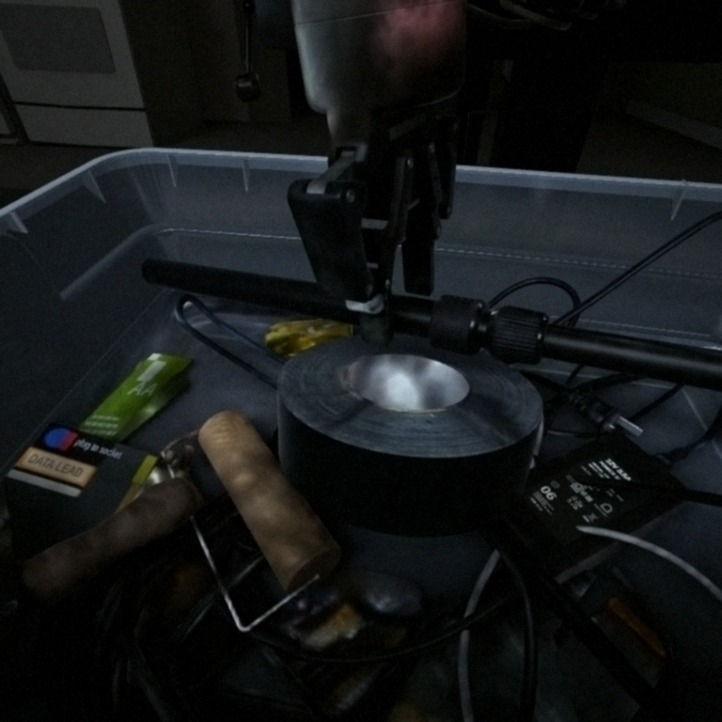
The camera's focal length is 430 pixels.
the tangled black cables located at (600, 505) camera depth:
0.234 m.
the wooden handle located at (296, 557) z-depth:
0.209 m.
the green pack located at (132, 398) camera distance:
0.324 m.
